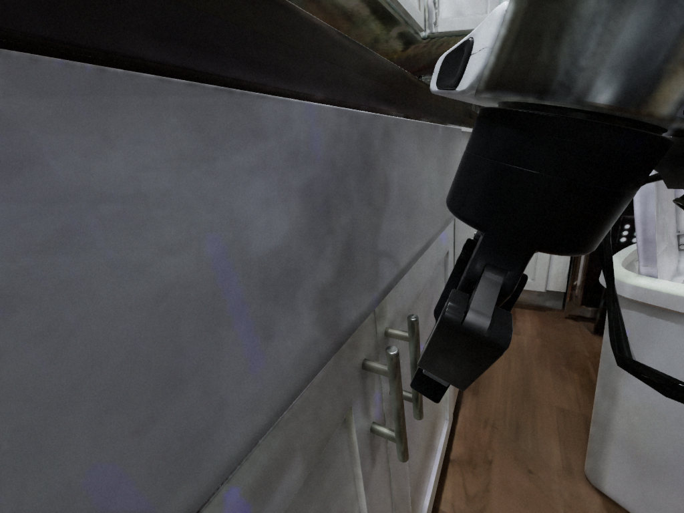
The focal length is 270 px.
Question: Give me the range from the camera to pixel <200, 455>. Use cm. Roughly is fine. Just the number.
Answer: 11

Question: Give me the range from the camera to pixel <542, 12>. Use cm. Roughly is fine. Just the number.
Answer: 10

Question: Give me the range from the camera to pixel <328, 282>. Use cm. Roughly is fine. Just the number.
Answer: 18

